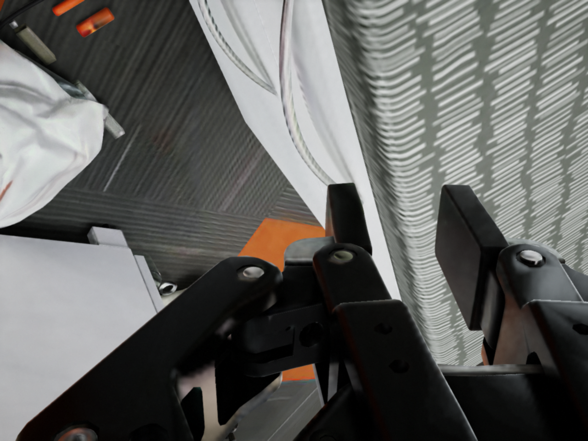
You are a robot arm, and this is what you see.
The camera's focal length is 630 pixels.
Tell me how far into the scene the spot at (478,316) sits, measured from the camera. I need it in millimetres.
About 143 mm
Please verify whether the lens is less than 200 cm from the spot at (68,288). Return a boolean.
True
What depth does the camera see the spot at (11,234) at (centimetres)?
About 103 cm
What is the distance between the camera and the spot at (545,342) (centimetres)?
About 10 cm
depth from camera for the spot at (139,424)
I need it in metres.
About 0.09 m
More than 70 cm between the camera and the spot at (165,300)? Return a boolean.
True
